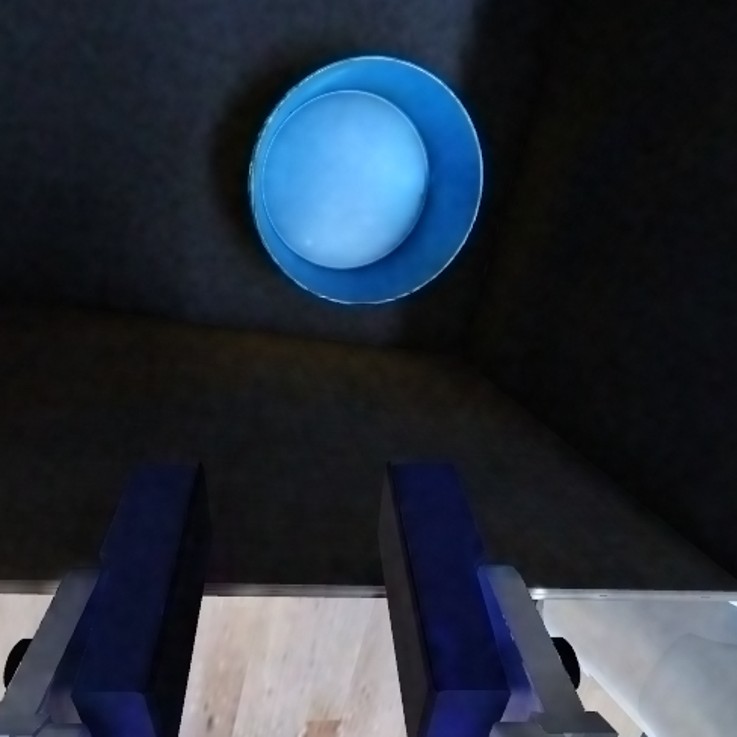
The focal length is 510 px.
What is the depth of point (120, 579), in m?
0.070
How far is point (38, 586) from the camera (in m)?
0.117
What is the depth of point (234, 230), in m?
0.297
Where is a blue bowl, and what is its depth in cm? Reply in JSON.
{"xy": [378, 130], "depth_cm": 28.2}
